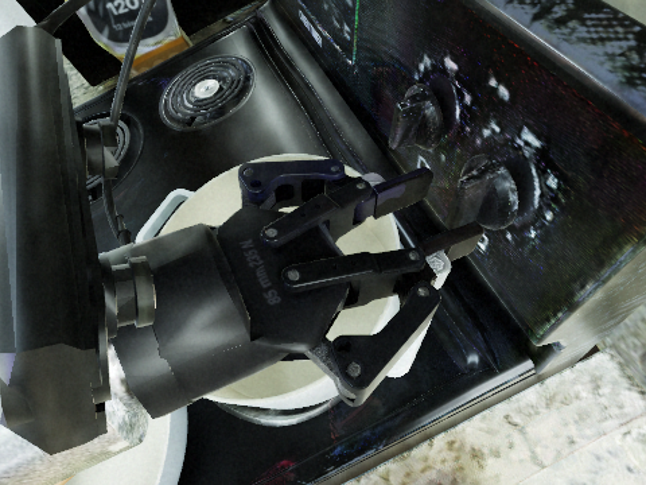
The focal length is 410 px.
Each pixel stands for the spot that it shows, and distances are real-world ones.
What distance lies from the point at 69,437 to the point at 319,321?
101 mm

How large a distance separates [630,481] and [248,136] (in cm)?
59.8

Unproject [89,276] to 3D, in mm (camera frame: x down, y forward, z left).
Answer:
(7, 90, 51)

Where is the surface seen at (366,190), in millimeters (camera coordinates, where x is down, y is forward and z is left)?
(-27, 219, -23)

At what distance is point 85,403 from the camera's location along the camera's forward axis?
0.297 ft

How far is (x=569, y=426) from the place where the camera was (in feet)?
1.312

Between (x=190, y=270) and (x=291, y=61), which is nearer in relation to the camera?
(x=190, y=270)

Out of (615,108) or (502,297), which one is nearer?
(615,108)

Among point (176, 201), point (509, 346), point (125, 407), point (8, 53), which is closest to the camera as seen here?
point (8, 53)

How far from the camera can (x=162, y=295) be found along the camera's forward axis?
0.512 feet

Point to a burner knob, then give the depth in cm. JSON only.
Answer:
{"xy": [494, 198], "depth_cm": 21.8}

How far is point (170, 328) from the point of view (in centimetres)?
15.3

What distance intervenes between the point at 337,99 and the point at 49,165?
1.760ft

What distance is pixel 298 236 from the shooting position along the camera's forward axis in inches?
8.03

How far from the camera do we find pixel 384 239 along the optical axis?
421 mm

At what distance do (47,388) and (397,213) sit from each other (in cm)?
42.5

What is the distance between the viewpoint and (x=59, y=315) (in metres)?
0.077

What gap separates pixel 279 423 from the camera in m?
0.417
